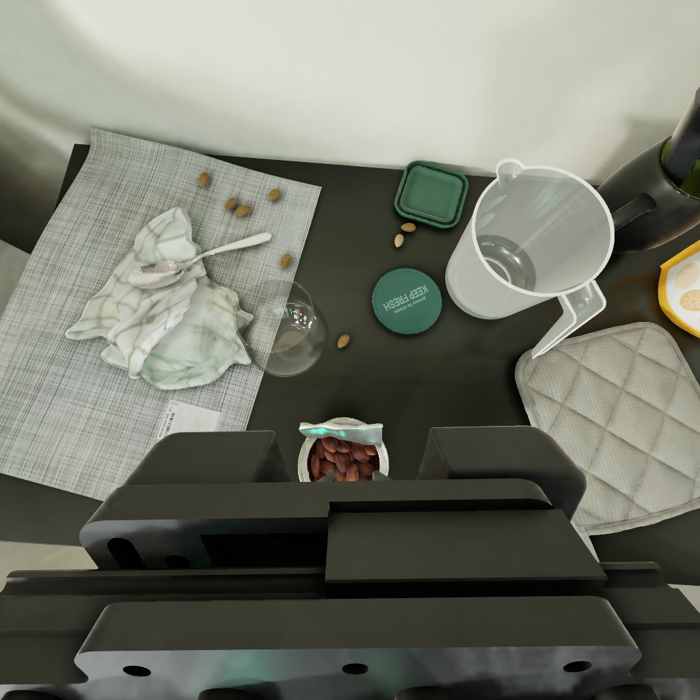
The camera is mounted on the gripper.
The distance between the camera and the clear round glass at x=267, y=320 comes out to 349 millimeters.
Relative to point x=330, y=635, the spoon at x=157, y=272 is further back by 336 millimeters.
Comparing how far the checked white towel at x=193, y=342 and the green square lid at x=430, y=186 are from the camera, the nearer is the checked white towel.
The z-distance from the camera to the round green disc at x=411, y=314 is 370 millimeters.
